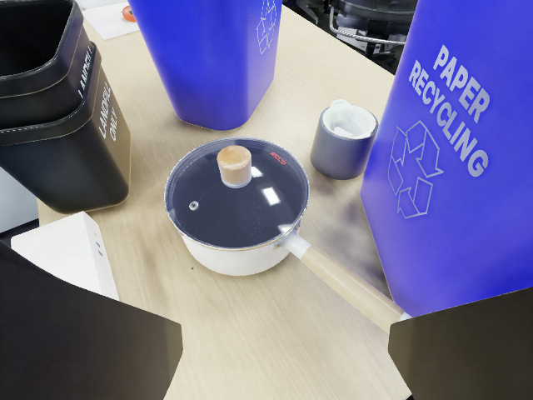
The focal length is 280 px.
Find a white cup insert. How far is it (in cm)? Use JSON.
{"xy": [356, 127], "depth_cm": 43.4}
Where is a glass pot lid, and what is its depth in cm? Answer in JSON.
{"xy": [262, 204], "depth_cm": 29.8}
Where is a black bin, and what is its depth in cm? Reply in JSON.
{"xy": [88, 165], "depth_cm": 32.6}
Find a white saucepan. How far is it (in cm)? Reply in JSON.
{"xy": [219, 262], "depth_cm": 31.6}
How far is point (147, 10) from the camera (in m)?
0.362
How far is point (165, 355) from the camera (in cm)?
8.3
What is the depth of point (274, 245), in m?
0.297
